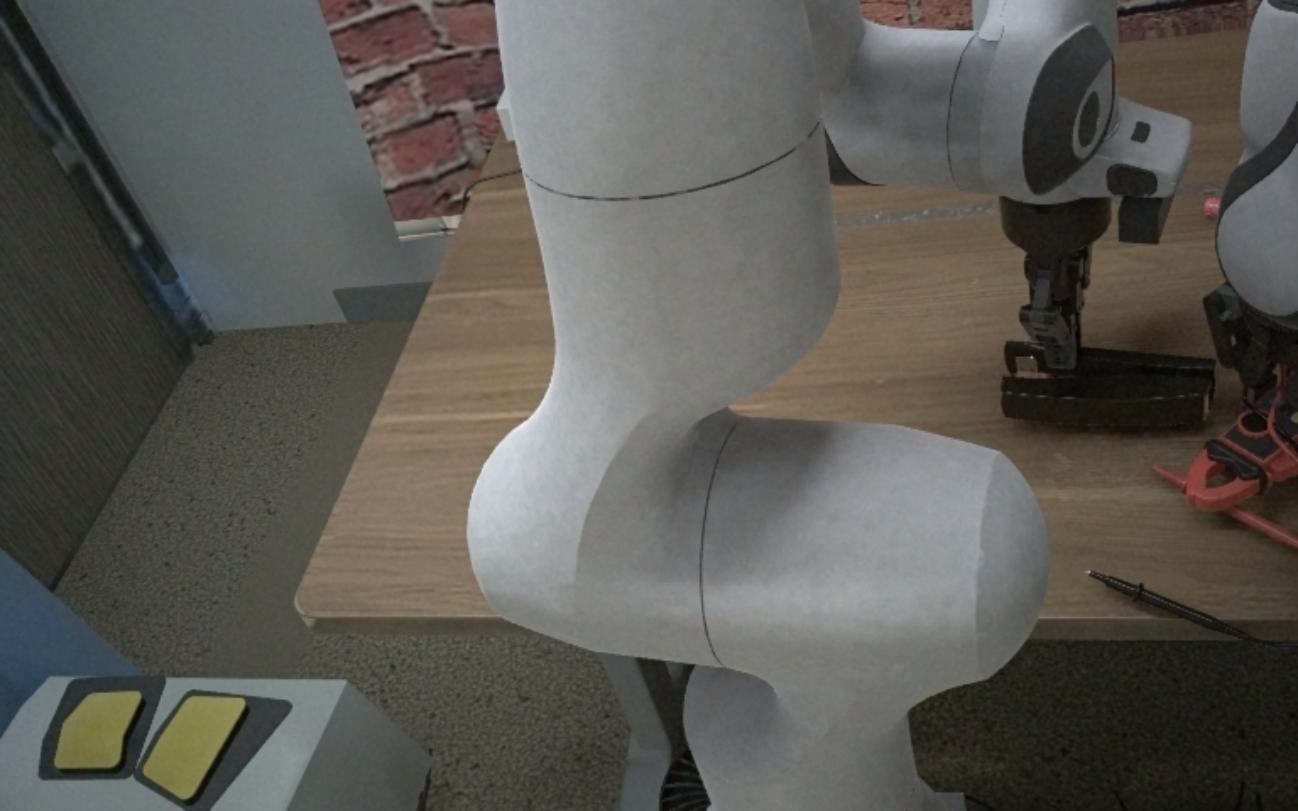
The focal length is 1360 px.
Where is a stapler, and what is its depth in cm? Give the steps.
Position in the image: (1150, 391)
Endpoints: (1002, 379), (1215, 397)
Span in the image = √((1215 - 1002)² + (397 - 379)²) = 214 px
True span ≈ 15.4 cm
Distance from the camera = focal length × true span / span in the image = 1360 × 15.4 / 214 = 97.9 cm
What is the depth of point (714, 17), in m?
0.423
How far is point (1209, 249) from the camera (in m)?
1.150
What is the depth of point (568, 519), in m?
0.551
